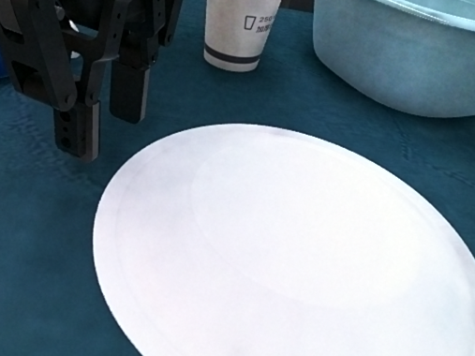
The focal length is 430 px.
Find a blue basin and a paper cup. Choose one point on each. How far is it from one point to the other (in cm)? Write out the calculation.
Blue basin: pixel (465, 26), depth ≈ 29.9 cm
Paper cup: pixel (231, 34), depth ≈ 37.2 cm
Gap in the image plane ≈ 15.9 cm
Depth gap = 37.2 - 29.9 = 7.3 cm
Straight-line distance = sqrt(gap in the image plane^2 + depth gap^2) = sqrt(15.9^2 + 7.3^2) = 17.5 cm
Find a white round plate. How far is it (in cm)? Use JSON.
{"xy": [230, 292], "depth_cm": 17.8}
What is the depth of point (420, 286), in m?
0.195
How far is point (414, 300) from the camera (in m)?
0.188
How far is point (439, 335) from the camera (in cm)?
18.4
